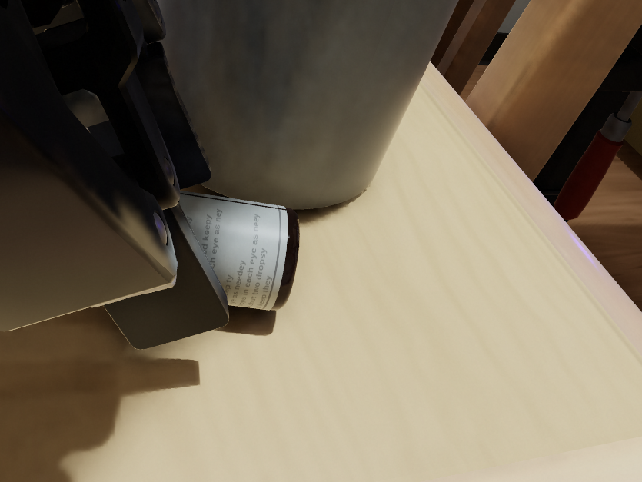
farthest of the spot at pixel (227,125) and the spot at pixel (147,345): the spot at pixel (227,125)
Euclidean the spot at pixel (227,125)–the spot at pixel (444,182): 0.086 m
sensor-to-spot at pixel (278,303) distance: 0.179 m
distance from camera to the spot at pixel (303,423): 0.167 m
